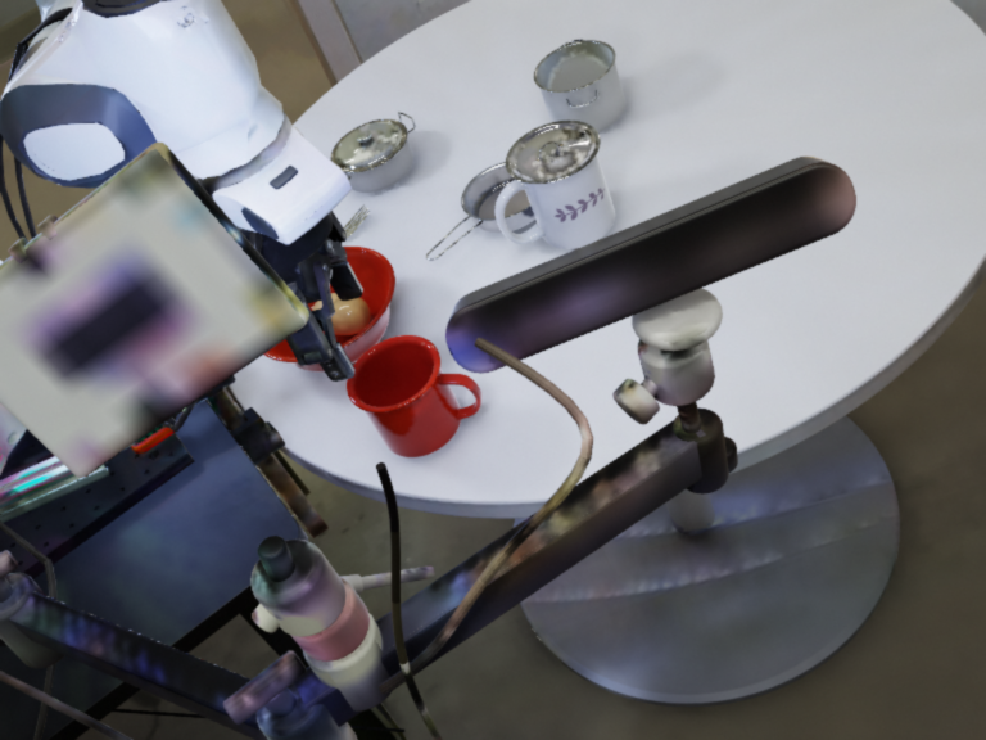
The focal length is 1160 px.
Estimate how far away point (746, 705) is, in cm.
160.8
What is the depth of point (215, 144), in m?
0.780
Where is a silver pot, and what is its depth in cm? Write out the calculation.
Location: (593, 91)
Endpoints: (541, 95), (619, 78)
Span in the image = √((619 − 541)² + (95 − 78)²) = 80 px
Physical span ≈ 9.0 cm
Distance = focal length × physical span ÷ span in the image = 1160 × 9.0 ÷ 80 = 130.5 cm
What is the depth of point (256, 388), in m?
1.233
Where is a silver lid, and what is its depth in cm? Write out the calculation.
Location: (561, 149)
Endpoints: (505, 168), (599, 136)
Span in the image = √((599 − 505)² + (168 − 136)²) = 99 px
Physical span ≈ 9.9 cm
Distance = focal length × physical span ÷ span in the image = 1160 × 9.9 ÷ 99 = 116.0 cm
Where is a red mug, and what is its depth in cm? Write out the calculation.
Location: (390, 375)
Endpoints: (367, 350), (453, 436)
Span in the image = √((453 − 367)² + (436 − 350)²) = 122 px
Physical span ≈ 11.4 cm
Distance = focal length × physical span ÷ span in the image = 1160 × 11.4 ÷ 122 = 108.4 cm
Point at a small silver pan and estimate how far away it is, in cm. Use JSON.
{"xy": [491, 186], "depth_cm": 132.8}
